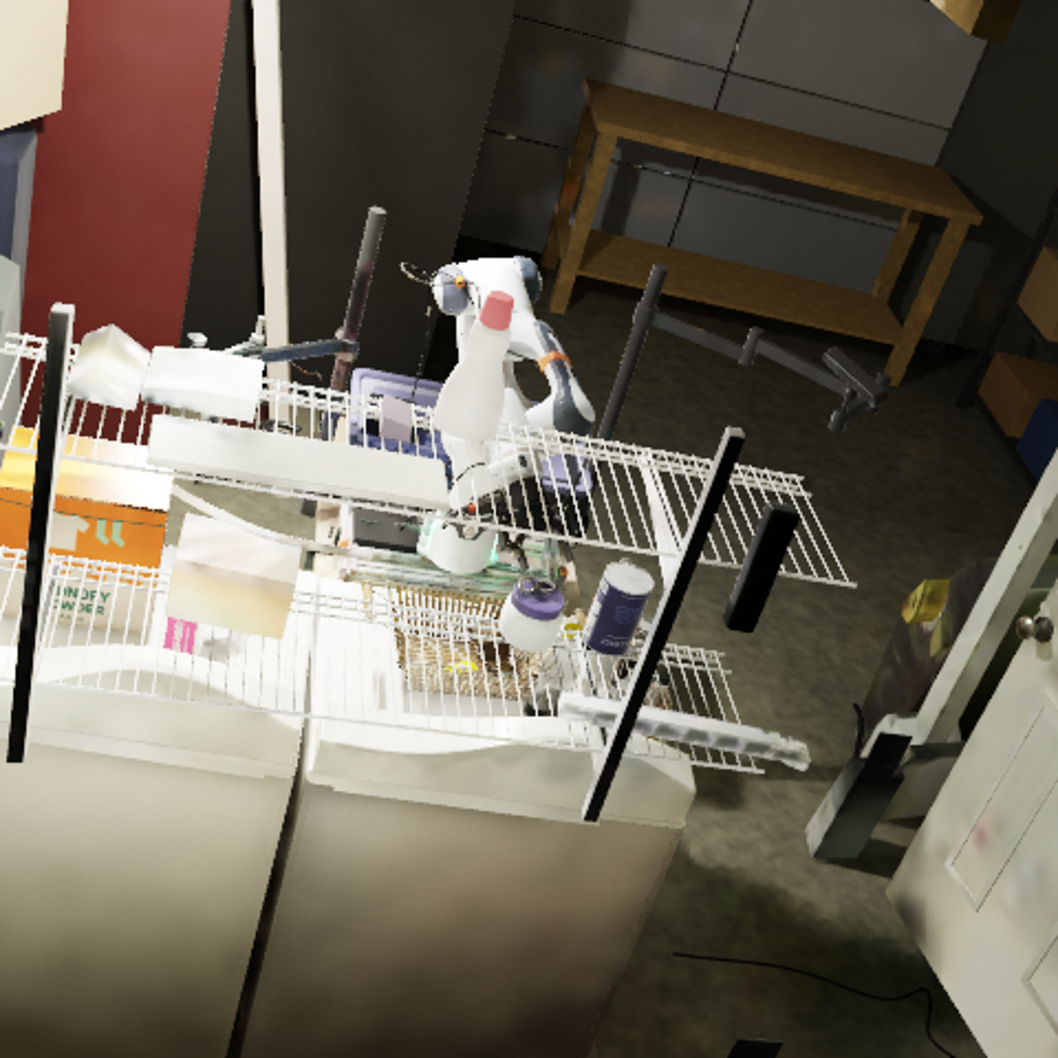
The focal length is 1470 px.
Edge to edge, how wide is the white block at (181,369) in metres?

Roughly 0.15 metres.

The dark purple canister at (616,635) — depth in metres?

Roughly 2.47 metres.

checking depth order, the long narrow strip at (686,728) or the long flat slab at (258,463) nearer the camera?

The long flat slab.

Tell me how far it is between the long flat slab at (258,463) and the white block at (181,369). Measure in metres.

Roughly 0.22 metres.

